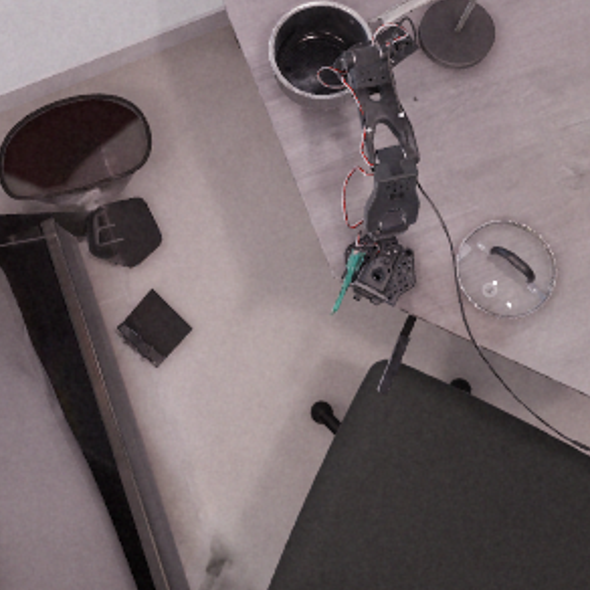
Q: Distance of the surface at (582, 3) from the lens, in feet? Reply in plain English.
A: Roughly 3.8 feet from the viewpoint.
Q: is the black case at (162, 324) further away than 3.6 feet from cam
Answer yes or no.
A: yes
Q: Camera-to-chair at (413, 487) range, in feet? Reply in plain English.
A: Its depth is about 4.2 feet.
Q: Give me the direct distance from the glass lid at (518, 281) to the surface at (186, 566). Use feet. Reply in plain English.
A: I get 3.6 feet.
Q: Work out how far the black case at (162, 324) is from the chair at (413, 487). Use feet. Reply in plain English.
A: ~2.6 feet
